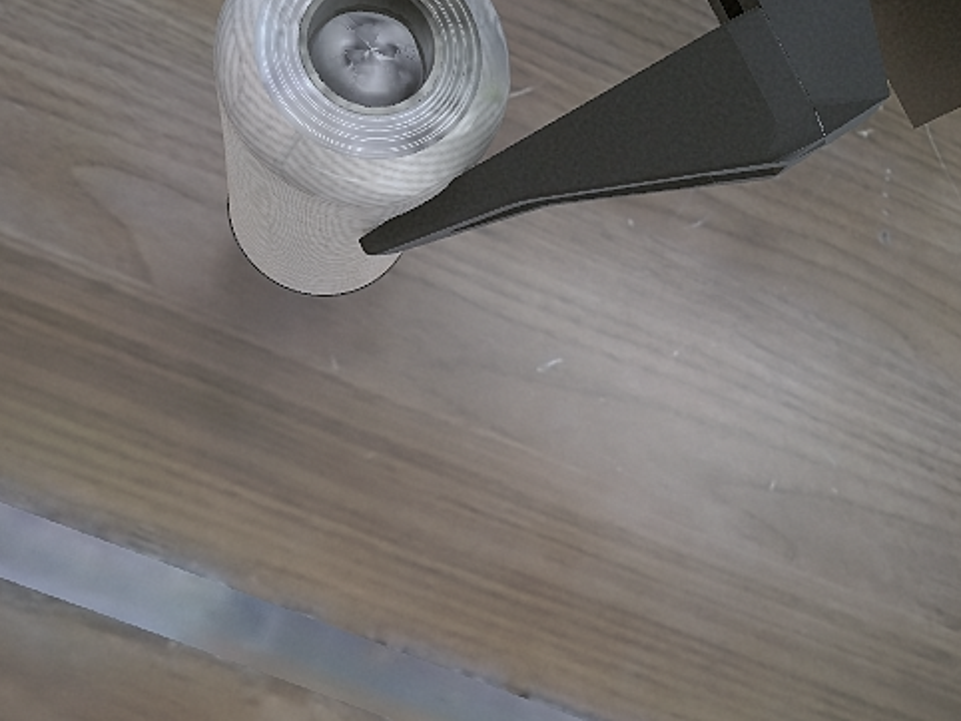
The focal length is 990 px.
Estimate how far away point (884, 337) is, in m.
0.337
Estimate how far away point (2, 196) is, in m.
0.281
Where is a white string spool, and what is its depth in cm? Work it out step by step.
Location: (335, 142)
Edges: (221, 121), (507, 94)
Apparent size = sqrt((507 - 221)^2 + (121 - 94)^2) = 287 px
Physical size ≈ 4.6 cm
Distance from the camera = focal length * physical size / apparent size = 990 * 4.6 / 287 = 15.9 cm
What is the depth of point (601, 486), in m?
0.307
